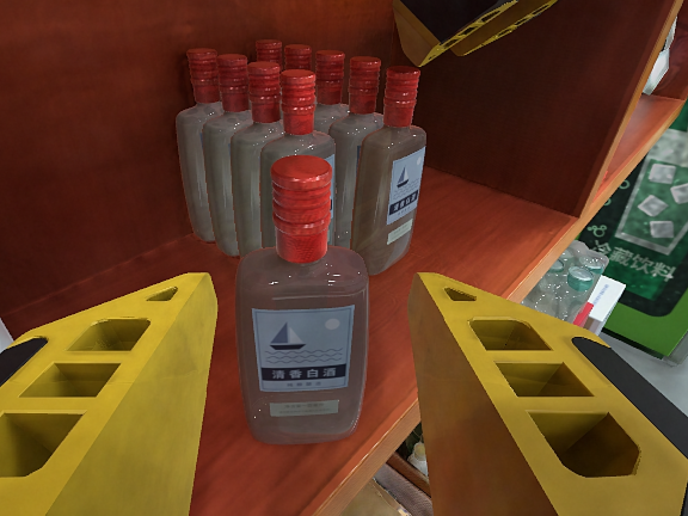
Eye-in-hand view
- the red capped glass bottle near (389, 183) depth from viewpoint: 30.5 cm
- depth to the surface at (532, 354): 7.0 cm
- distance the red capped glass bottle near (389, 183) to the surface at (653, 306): 173.8 cm
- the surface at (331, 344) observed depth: 18.3 cm
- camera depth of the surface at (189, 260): 36.0 cm
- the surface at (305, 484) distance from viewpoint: 21.4 cm
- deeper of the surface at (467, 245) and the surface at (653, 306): The surface at (653, 306)
